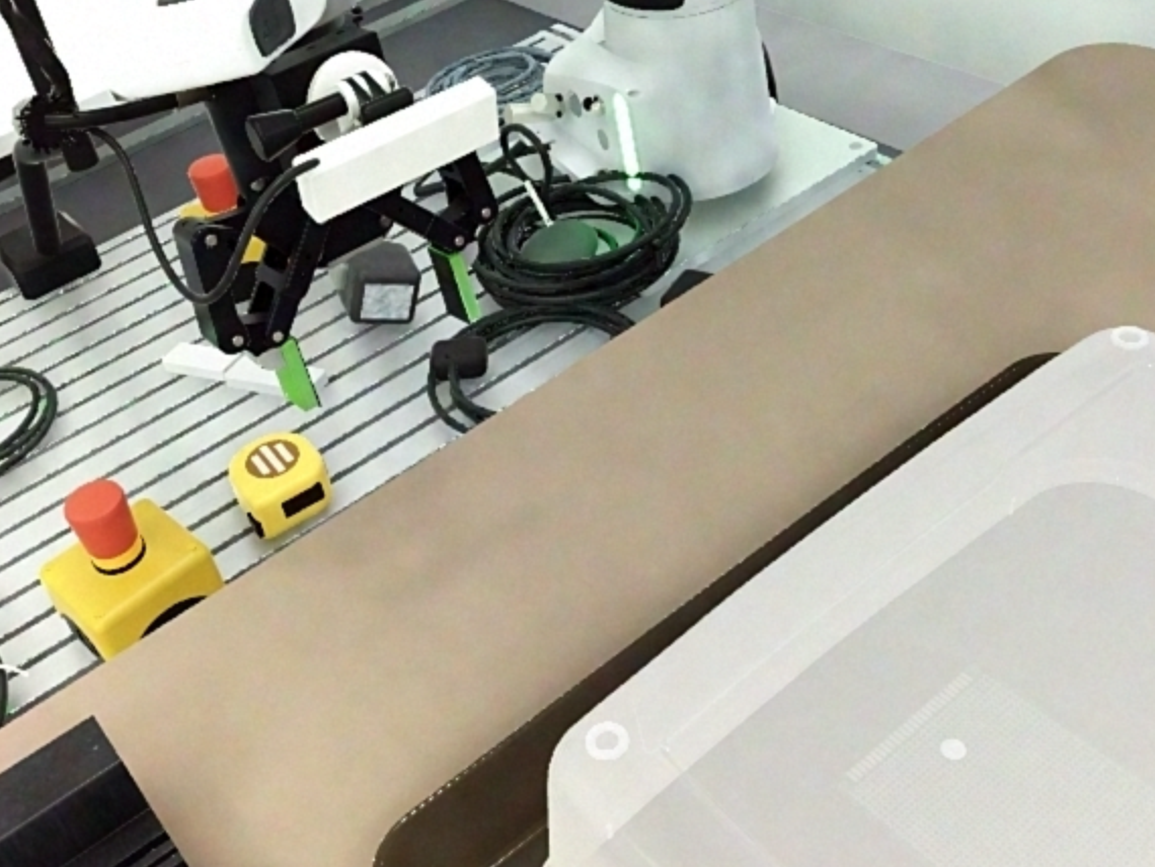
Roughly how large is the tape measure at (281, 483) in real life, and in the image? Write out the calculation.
Real size: about 6.3 cm
Edges: (259, 438), (301, 522)
Size in the image = sqrt((301 - 259)^2 + (522 - 438)^2) = 94 px
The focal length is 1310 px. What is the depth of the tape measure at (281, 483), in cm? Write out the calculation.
Depth = focal length * real size / size in the image = 1310 * 6.3 / 94 = 87.8 cm
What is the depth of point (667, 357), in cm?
69.1
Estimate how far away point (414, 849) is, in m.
0.466
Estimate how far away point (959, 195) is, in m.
0.761
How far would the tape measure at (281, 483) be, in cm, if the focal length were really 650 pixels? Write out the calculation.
Depth = focal length * real size / size in the image = 650 * 6.3 / 94 = 43.6 cm
